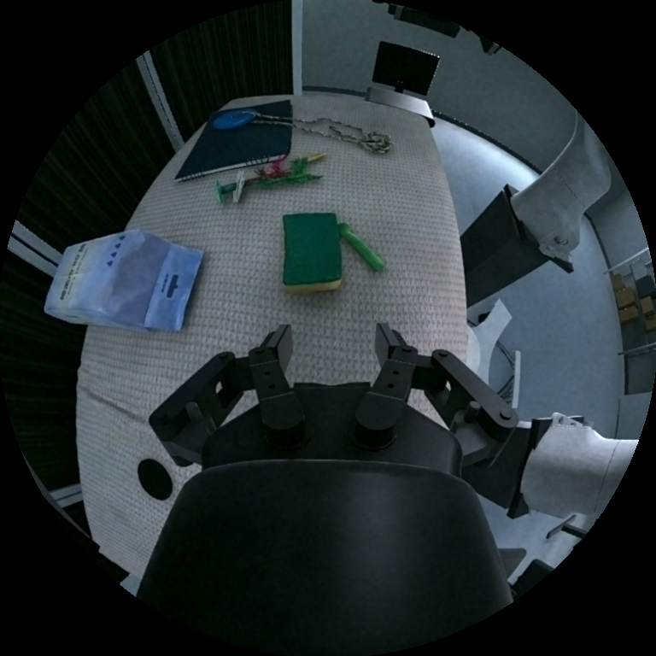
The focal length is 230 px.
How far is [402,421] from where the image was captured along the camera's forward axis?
0.219 ft

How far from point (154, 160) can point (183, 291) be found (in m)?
0.618

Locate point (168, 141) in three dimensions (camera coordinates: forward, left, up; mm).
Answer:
(422, 508, 595)

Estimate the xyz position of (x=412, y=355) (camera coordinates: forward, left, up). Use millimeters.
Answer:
(104, -40, -13)

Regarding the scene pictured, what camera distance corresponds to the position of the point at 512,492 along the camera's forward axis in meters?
0.207

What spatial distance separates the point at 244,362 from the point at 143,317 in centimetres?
19.1

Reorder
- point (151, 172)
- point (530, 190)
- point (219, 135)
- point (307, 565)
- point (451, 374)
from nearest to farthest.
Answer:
point (307, 565)
point (451, 374)
point (530, 190)
point (219, 135)
point (151, 172)

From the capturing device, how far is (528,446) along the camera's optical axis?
22.3cm

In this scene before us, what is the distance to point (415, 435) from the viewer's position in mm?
61

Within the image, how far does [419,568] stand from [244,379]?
4.31 inches

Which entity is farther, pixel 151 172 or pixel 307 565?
pixel 151 172

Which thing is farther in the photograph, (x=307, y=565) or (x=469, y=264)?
(x=469, y=264)

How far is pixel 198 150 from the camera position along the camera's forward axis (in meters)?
0.307

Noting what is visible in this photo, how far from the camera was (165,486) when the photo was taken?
18.5 cm

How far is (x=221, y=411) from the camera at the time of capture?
0.095 m

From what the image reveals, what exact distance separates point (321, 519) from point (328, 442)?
4.3 cm

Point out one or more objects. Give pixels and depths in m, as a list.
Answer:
- feathered shuttlecock toy [244,183]: 0.271 m
- dark blue spiral notebook [239,148]: 0.311 m
- blue disc [240,120]: 0.318 m
- green cylinder [362,251]: 0.261 m
- braided cord [370,140]: 0.324 m
- light blue tissue pack [90,273]: 0.164 m

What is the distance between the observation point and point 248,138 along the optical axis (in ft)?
1.049
